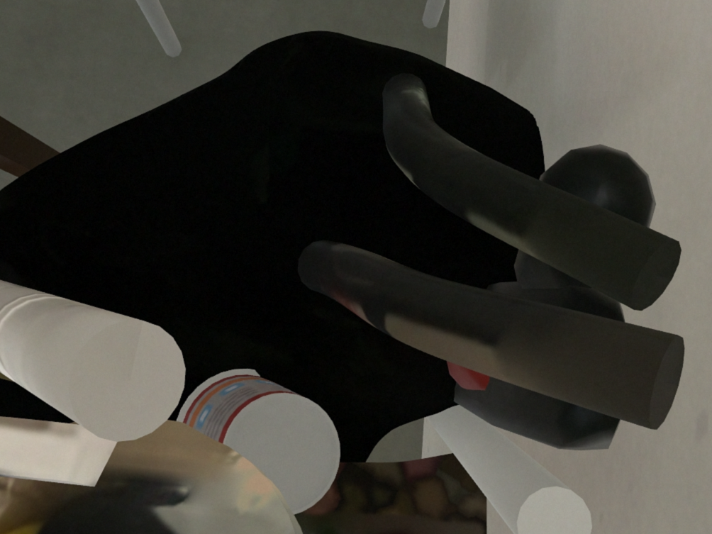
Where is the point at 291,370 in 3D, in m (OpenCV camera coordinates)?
(-0.043, 0.069, 0.515)

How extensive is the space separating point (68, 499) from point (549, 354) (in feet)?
0.552

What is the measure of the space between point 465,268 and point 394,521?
22.2 cm

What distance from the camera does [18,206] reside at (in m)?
0.561

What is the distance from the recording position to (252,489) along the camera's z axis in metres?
0.246

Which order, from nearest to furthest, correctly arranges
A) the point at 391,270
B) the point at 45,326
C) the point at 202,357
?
the point at 45,326 → the point at 391,270 → the point at 202,357

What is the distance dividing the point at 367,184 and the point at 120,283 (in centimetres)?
21.4

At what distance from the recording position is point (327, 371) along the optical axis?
1.630 feet

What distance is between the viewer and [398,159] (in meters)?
0.316

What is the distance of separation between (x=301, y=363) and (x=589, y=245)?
0.301 m

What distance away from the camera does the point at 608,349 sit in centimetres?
23.4

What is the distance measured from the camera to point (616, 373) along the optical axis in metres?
0.230

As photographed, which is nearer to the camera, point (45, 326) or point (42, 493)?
point (45, 326)

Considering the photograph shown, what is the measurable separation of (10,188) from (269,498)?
0.413m

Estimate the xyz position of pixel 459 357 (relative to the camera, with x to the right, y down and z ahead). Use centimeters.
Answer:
(3.7, 3.2, 27.7)

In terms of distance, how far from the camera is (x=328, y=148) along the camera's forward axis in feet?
1.480

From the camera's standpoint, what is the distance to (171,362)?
0.561 ft

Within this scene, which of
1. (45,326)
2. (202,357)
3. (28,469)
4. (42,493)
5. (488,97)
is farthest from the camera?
(202,357)

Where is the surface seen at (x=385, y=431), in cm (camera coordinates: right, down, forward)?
(2.4, 13.5, 64.0)

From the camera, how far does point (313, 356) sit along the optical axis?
19.62 inches

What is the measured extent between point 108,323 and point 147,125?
0.403 meters

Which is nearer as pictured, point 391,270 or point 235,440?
point 391,270

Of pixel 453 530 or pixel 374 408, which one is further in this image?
pixel 453 530
